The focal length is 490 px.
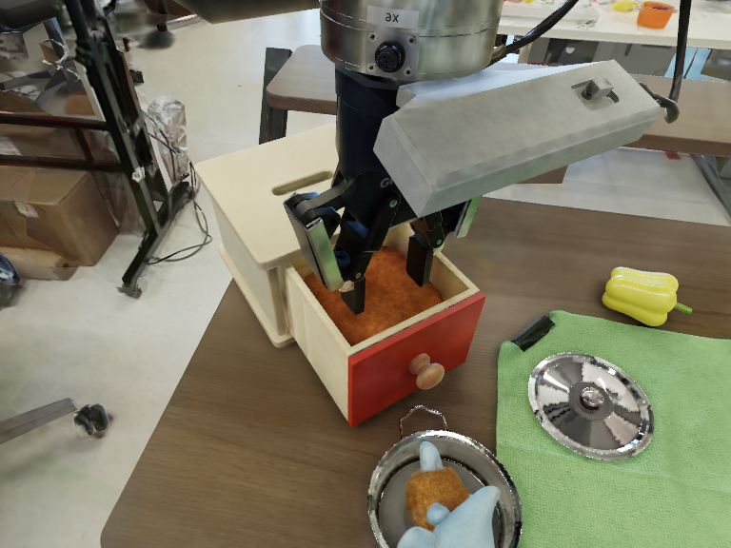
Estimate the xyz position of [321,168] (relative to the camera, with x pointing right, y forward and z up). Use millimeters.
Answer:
(-40, 439, 94)

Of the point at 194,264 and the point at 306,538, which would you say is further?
the point at 194,264

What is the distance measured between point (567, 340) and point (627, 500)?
0.14m

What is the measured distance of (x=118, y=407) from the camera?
3.773 ft

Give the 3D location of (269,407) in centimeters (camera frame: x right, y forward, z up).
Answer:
(-7.7, 39.6, -10.8)

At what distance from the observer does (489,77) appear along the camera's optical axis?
0.22 meters

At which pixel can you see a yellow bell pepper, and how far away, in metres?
[624,296], 0.453 metres

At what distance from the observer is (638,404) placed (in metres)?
0.40

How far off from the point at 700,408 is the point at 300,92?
0.47 m

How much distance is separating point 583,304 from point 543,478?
0.19m

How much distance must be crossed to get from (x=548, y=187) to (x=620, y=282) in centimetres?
149.5

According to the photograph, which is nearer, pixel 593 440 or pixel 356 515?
pixel 356 515

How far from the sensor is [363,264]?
319 millimetres

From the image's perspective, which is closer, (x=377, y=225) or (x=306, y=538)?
(x=377, y=225)

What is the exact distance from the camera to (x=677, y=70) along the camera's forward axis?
319 mm

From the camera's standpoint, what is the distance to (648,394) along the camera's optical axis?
0.41 m

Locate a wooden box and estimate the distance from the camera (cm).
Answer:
(435, 348), 36.6 cm

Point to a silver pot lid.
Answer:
(595, 406)

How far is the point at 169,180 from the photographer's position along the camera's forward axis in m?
1.80

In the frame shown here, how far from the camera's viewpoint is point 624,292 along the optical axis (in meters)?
0.45
